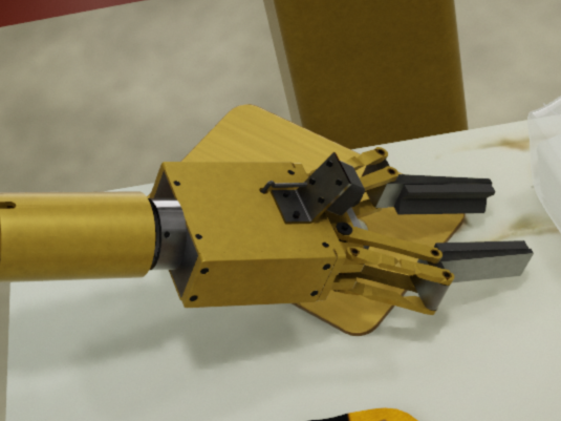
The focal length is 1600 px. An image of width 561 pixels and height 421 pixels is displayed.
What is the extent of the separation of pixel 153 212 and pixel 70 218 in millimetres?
71

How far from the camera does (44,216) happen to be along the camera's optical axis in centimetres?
88.3

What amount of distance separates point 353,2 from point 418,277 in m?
0.466

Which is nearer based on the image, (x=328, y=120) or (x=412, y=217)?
(x=412, y=217)

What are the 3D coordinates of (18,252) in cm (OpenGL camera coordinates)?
(-14.3, -2.3, -87.5)

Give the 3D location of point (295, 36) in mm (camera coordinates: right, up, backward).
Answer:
(13, 154, -1412)

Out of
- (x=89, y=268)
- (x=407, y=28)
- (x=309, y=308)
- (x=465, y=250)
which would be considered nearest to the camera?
(x=89, y=268)

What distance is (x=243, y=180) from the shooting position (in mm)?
965

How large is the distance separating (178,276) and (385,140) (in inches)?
24.98

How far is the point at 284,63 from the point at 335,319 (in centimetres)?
49.3

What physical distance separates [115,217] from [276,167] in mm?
126

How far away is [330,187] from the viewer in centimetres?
95.0

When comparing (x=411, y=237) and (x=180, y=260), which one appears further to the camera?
(x=411, y=237)

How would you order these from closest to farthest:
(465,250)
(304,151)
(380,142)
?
(465,250) → (304,151) → (380,142)

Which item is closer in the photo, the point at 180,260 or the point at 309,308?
the point at 180,260

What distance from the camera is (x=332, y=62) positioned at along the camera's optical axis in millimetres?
1444

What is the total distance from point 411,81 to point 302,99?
103 millimetres

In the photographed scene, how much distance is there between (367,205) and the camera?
1.036 m

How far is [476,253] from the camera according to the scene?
0.998 m

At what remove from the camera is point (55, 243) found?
34.75 inches

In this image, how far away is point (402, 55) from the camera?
1457 millimetres

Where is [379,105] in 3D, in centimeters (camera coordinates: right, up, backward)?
(9.2, 9.8, -150.0)

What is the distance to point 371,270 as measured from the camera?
991 millimetres
